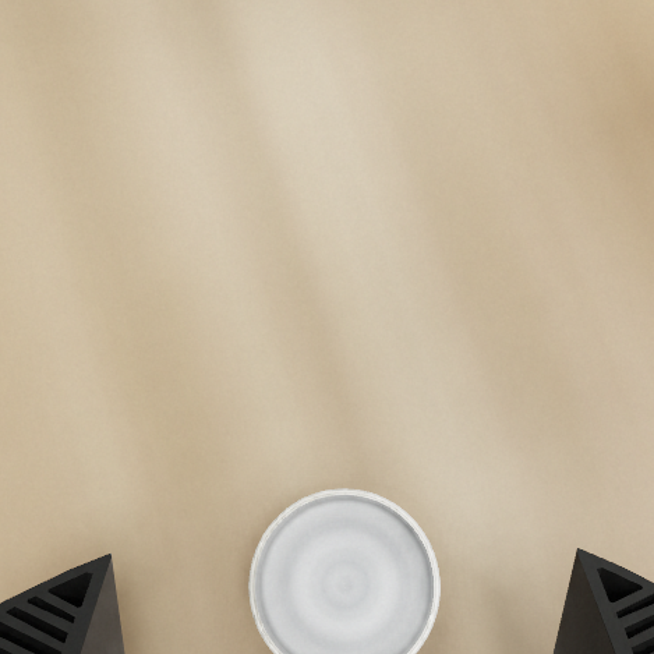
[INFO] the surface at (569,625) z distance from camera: 114 millimeters
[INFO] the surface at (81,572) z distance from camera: 109 millimeters
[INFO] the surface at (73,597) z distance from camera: 110 millimeters
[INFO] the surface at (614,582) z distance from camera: 109 millimeters
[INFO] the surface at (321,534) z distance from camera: 170 millimeters
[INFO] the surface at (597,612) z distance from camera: 104 millimeters
